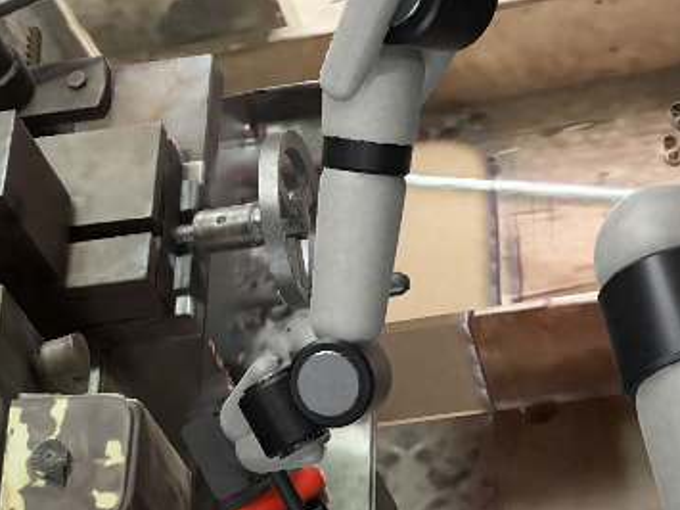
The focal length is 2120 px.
Q: Depth of the grey handwheel near 286,227 from the viewer in m? Tell me briefly.
A: Around 1.59 meters.
Q: Who's farther from the camera here, the long silver tube near 424,181 or the spot at 248,240? Answer in a sentence.
A: The long silver tube near 424,181, it's more distant.
Q: depth of the spot at 487,131 relative to the spot at 338,117, how much more
Report lengths in m. Tell me briefly.
A: 1.19 meters behind.
Q: Say the depth of the spot at 133,376. Report lengths in m. Tell me briefly.
A: Approximately 1.66 meters.
Q: Need the closer of the spot at 617,129 and the spot at 204,428 to the camera. Tell me briefly.
A: Looks like the spot at 204,428.
Q: Can you tell how far the spot at 518,397 is from the camera in m? Answer in a sentence.
A: I'd say 2.42 meters.
Q: How far do you reckon the grey handwheel near 286,227 is from the long silver tube near 424,181 in m? Tell me briefly.
A: Straight line: 1.06 meters.
Q: What is the direct line distance between the spot at 487,131 and the spot at 133,376 in m? Answer in a sentence.
A: That's roughly 1.09 meters.
